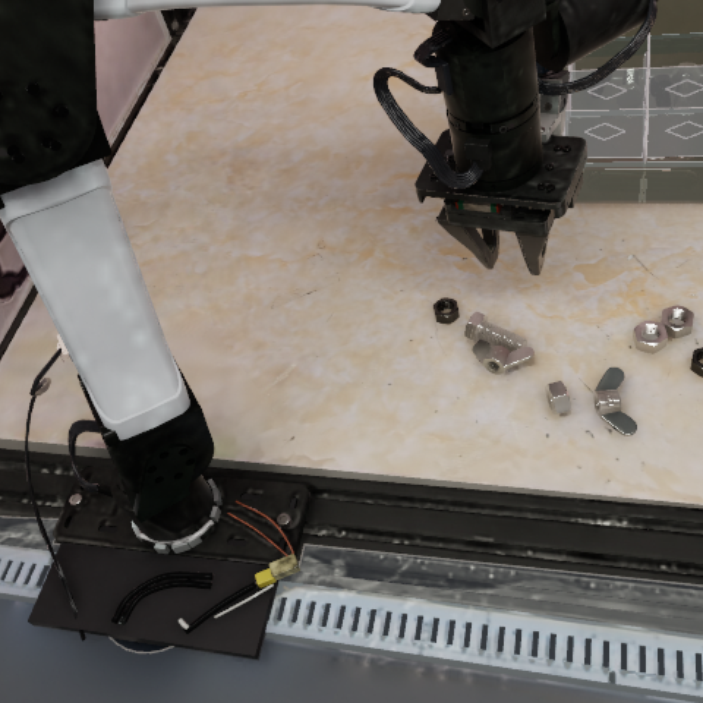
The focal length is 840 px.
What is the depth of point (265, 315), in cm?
77.4
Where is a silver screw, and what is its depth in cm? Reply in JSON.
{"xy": [498, 336], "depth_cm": 68.6}
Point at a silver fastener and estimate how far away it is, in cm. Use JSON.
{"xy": [497, 362], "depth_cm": 66.8}
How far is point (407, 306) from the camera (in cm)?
74.6
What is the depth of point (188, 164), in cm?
94.1
